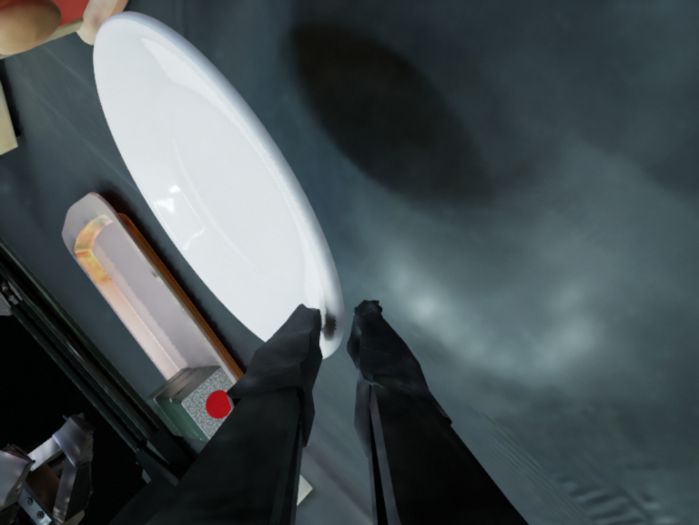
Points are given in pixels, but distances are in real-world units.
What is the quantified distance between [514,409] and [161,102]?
0.524 feet

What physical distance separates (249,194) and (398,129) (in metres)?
0.055

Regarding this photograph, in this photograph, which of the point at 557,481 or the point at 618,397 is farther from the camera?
the point at 557,481

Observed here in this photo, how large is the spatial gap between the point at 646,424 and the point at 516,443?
0.201ft

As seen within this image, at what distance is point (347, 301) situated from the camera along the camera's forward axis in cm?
25.8

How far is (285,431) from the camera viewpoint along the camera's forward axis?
4.13 inches

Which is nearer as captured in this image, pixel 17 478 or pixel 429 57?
pixel 429 57

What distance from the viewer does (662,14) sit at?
0.384 feet

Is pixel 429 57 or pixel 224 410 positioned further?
pixel 224 410

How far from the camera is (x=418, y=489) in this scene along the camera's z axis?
9.3 centimetres

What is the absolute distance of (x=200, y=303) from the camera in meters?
0.380

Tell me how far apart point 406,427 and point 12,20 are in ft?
0.522

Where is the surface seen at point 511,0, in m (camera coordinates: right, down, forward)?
(0.037, -0.059, 0.136)

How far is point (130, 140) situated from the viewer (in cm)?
17.9

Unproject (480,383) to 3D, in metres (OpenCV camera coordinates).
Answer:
(0.049, 0.046, 0.227)

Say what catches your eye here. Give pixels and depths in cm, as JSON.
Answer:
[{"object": "green sushi slice", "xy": [175, 412], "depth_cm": 41.6}, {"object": "tray", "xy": [99, 249], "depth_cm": 45.1}, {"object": "white plate", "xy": [210, 138], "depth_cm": 15.0}]

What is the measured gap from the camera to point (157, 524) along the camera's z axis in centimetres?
8.7

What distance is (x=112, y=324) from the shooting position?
574mm
